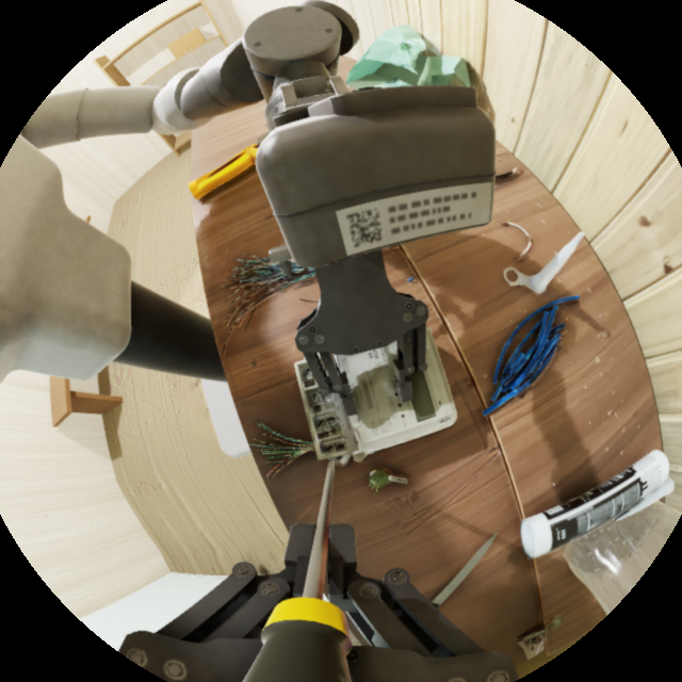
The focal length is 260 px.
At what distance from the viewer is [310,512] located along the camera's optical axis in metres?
0.237

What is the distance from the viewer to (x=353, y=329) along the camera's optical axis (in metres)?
0.169

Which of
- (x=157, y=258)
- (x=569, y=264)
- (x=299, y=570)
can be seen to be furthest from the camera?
(x=157, y=258)

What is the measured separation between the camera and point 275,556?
3.363 feet

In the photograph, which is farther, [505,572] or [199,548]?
[199,548]

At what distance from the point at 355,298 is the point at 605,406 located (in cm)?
32.7

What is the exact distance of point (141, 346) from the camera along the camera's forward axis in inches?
11.99

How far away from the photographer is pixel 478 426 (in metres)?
0.249

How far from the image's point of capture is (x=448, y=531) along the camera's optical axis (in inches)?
8.69

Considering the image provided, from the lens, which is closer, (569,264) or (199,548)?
(569,264)

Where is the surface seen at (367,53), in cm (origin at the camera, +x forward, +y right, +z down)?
(28.8, 5.0, -55.5)

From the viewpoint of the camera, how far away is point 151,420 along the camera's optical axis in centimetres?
118.7

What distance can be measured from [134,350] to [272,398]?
9.00 inches

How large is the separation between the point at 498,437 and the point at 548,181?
381 millimetres

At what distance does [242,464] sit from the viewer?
3.451 feet

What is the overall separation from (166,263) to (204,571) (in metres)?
2.032

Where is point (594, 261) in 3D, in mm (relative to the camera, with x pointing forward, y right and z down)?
(222, 334, -105)
